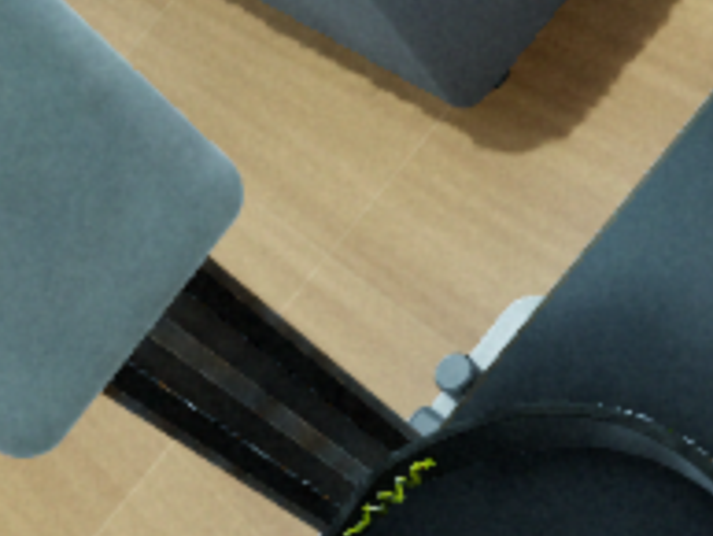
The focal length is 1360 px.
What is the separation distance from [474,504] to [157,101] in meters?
0.215

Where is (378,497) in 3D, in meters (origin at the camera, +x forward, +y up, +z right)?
(0.512, -0.088, 0.008)

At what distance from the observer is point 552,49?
5.415ft

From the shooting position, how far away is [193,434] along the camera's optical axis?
820mm

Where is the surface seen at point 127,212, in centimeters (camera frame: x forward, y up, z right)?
(58.2, 2.3, -9.7)

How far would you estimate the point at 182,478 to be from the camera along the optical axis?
1615mm

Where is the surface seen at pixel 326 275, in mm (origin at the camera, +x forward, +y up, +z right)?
(1658, -10, -36)

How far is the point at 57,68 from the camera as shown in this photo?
534 millimetres

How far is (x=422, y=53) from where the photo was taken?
150.4 centimetres

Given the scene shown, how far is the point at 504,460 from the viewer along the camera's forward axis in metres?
0.525

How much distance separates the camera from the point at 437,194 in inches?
64.20

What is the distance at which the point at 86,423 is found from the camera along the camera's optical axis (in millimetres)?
1744

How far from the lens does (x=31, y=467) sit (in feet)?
5.763
